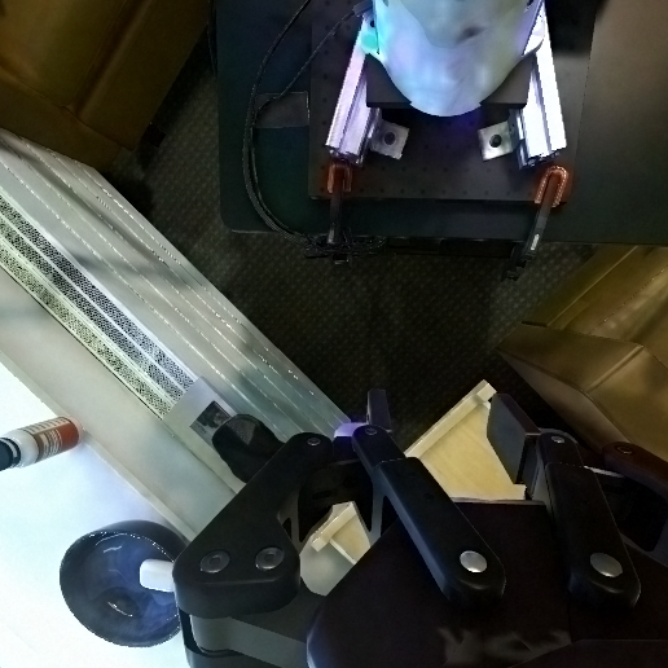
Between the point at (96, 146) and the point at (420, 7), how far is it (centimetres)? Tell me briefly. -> Roughly 116.9cm in a straight line.
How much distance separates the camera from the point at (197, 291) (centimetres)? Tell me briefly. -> Somewhere near 106.6cm.
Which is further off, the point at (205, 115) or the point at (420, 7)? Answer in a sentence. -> The point at (205, 115) lies farther out.
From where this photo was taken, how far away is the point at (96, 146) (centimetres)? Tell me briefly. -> Roughly 121.3cm from the viewpoint.
